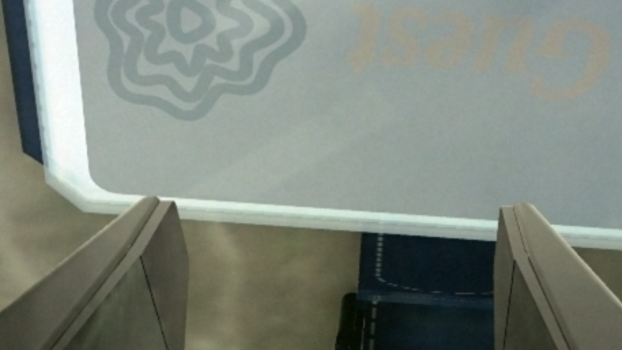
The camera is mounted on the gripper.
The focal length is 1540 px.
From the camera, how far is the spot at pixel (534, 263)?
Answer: 0.120m.
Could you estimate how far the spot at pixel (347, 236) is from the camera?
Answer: 0.203m.
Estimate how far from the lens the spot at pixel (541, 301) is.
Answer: 0.111m.
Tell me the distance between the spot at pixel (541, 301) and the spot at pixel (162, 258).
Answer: 0.039m.
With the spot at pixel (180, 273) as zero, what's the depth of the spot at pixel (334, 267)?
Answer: 0.060m.
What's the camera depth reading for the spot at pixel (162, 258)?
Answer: 0.137m.
